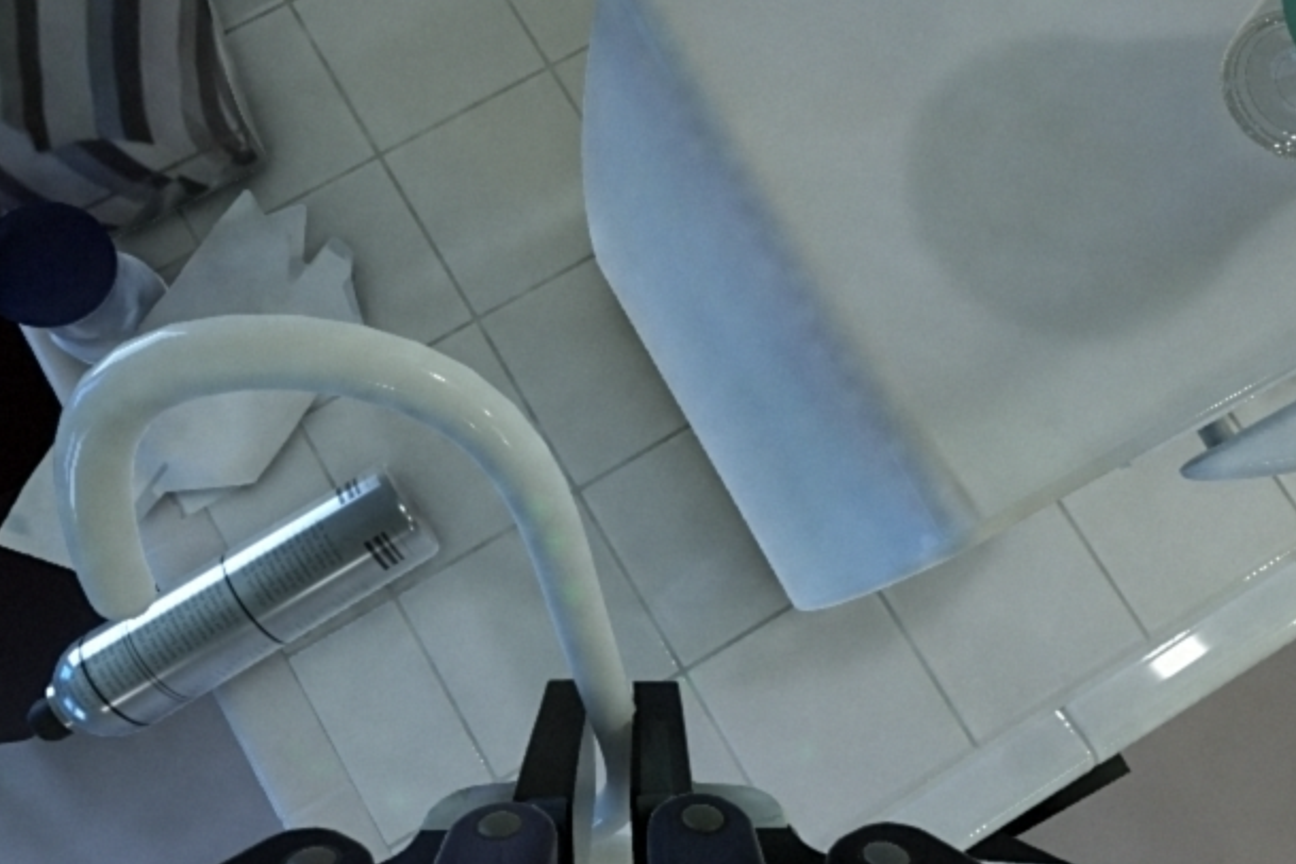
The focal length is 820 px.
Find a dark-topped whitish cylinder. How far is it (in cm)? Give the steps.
Location: (79, 290)
Edge pixels: (27, 325), (103, 225)
Size in pixels = sqrt((103 - 27)^2 + (325 - 225)^2) = 126 px
Physical size ≈ 5.7 cm
Depth = focal length * physical size / size in pixels = 820 * 5.7 / 126 = 37.1 cm
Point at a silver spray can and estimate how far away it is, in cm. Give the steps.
Location: (179, 635)
Edge pixels: (32, 731), (414, 502)
Size in pixels = sqrt((414 - 32)^2 + (731 - 502)^2) = 445 px
Physical size ≈ 20.8 cm
Depth = focal length * physical size / size in pixels = 820 * 20.8 / 445 = 38.3 cm
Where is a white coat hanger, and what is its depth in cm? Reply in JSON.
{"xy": [124, 582], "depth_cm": 9.6}
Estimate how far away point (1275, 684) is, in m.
1.356
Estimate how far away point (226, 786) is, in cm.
129.6
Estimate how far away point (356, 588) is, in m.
0.395
